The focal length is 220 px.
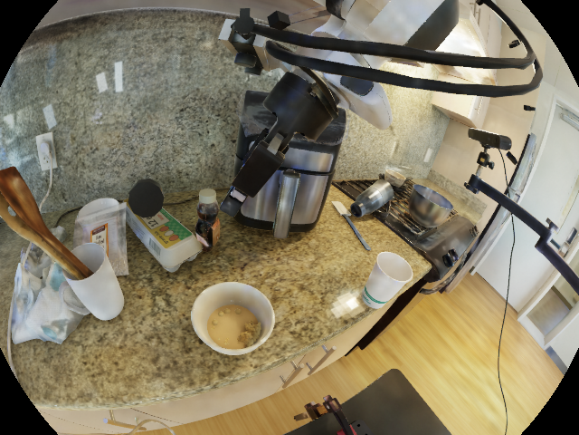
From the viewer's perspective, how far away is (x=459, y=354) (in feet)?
3.672

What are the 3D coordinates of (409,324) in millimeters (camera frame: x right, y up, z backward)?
(925, -827, -1371)

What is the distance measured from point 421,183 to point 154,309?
1.741 m

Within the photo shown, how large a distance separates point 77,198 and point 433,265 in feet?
3.928

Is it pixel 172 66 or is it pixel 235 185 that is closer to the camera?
pixel 235 185

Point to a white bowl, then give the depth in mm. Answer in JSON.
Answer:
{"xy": [239, 294], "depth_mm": 364}

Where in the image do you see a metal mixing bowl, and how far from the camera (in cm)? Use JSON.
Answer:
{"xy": [419, 206], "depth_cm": 71.6}

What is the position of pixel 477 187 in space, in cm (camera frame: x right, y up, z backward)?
(42.4, 6.8, -36.2)

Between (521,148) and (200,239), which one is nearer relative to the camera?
(200,239)

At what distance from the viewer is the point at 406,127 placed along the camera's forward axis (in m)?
1.115

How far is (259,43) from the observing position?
13.2cm

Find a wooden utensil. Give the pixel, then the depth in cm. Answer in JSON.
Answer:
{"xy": [68, 268], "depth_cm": 21.0}

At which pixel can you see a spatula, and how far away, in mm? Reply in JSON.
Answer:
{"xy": [339, 207], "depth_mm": 795}

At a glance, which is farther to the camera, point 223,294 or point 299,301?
point 299,301

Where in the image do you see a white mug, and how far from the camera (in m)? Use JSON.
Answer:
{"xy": [108, 297], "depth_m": 0.255}

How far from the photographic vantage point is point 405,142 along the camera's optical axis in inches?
47.05

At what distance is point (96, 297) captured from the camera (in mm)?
232

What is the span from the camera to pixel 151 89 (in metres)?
0.453

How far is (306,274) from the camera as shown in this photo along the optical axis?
49.6 centimetres

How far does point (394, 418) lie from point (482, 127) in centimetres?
191.0

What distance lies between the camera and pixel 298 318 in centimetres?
39.1

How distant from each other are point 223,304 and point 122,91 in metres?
0.610
